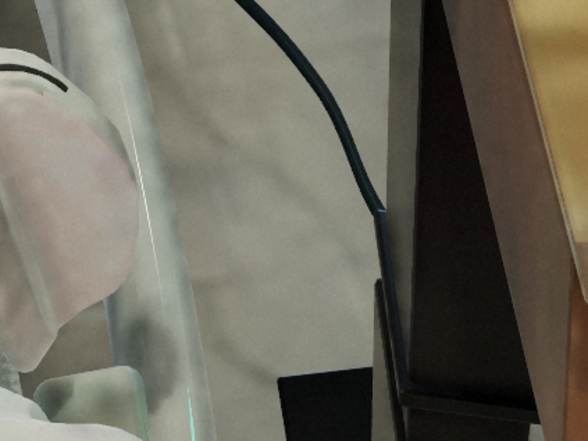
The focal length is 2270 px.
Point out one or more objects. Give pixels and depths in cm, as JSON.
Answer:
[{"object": "stove knob", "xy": [17, 170], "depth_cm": 34.4}]

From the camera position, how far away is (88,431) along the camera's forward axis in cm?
28.8

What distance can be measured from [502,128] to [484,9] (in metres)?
0.028

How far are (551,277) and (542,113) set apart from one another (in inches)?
1.85

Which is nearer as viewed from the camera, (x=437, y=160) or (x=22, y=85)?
(x=22, y=85)

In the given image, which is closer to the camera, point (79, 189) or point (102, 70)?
point (79, 189)

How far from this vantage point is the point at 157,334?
43.7 centimetres

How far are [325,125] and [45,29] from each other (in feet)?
3.600

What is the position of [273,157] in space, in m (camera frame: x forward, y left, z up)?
(1.621, 0.015, 0.045)

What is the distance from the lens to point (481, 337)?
2.473ft

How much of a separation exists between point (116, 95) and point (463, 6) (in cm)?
8.0

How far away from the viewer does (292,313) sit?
1.509 m

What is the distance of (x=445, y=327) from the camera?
2.459ft

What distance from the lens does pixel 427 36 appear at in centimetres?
66.5

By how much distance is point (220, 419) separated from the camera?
1441mm

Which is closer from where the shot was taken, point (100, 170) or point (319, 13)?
point (100, 170)

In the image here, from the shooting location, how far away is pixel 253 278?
60.32 inches

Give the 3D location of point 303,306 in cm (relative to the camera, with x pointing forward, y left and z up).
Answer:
(151.3, -0.6, -5.7)
